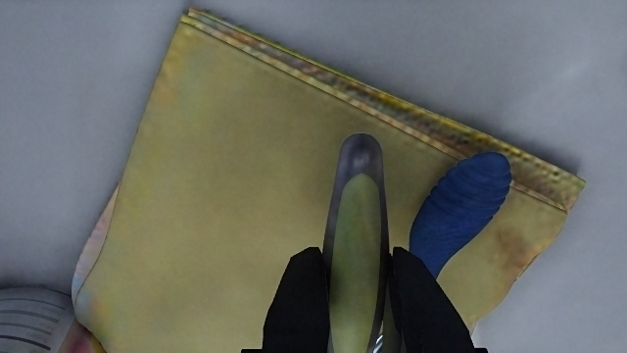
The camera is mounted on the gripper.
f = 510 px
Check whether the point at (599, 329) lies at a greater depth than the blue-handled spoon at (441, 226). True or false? True
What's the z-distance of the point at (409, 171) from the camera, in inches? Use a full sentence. The point at (409, 171) lies at roughly 6.7 in from the camera.
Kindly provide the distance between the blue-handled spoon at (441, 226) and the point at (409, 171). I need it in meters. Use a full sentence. The segment joining the blue-handled spoon at (441, 226) and the point at (409, 171) has a length of 0.021 m.
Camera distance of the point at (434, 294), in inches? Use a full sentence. The estimated depth of the point at (434, 294) from the camera is 5.2 in.
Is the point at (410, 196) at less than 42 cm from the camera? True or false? True
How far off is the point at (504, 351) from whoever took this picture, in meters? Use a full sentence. The camera sees the point at (504, 351) at a depth of 0.238 m.
